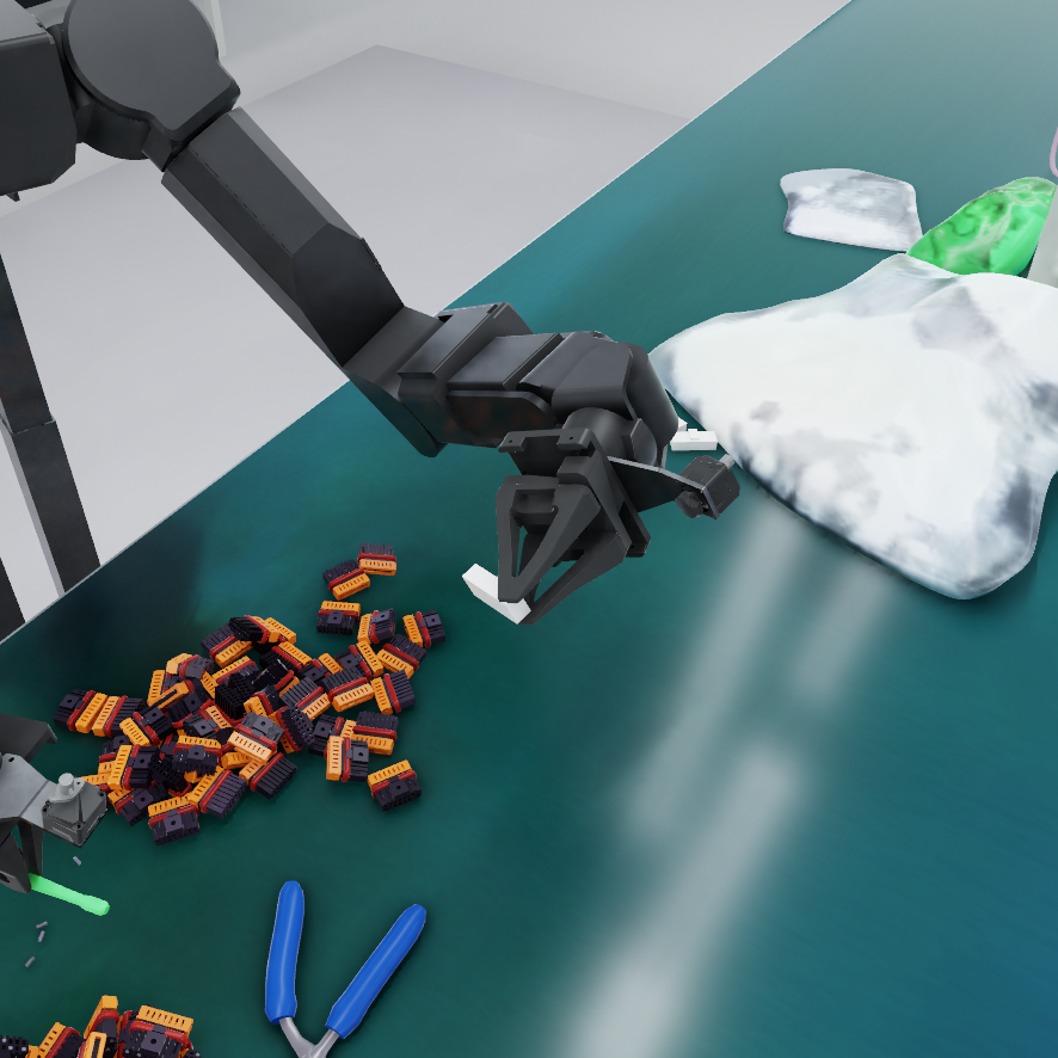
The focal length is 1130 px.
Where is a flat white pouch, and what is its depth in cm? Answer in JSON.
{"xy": [886, 216], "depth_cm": 162.0}
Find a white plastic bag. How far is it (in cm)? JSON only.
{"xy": [928, 442], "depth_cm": 110.4}
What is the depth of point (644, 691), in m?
0.954
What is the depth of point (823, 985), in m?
0.759
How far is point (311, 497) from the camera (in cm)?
114.9
